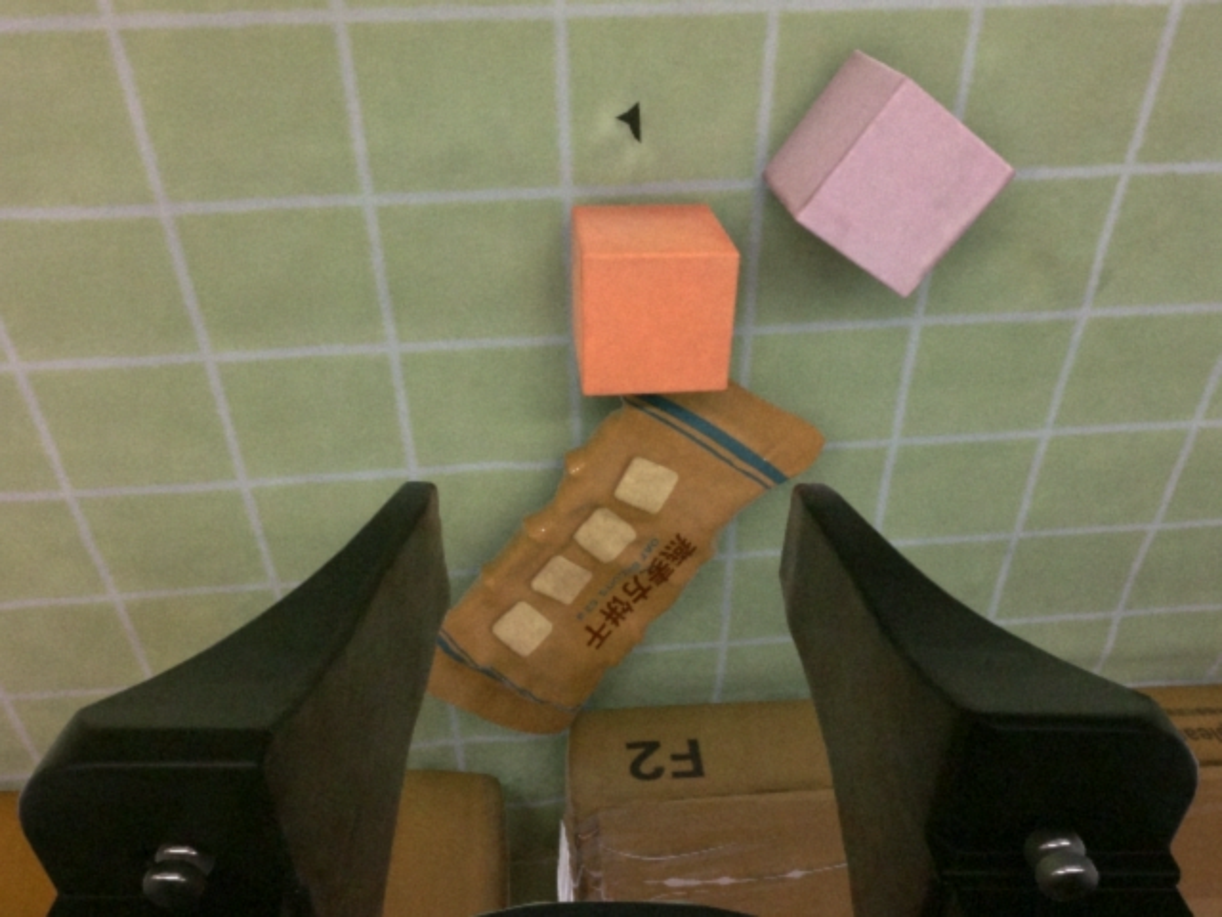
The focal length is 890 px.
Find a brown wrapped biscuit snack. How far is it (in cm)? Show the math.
Pixel: (543, 595)
Endpoints: (456, 707), (751, 391)
Size in pixels = sqrt((751 - 456)^2 + (707 - 391)^2) = 432 px
Actual size ≈ 13.9 cm
Depth = focal length * actual size / size in pixels = 890 * 13.9 / 432 = 28.6 cm
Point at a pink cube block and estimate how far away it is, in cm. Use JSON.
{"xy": [863, 174], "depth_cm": 18.7}
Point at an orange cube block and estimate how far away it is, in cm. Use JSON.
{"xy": [648, 323], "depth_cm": 20.0}
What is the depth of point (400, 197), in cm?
21.4
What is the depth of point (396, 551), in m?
0.123
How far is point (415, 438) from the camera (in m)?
0.252
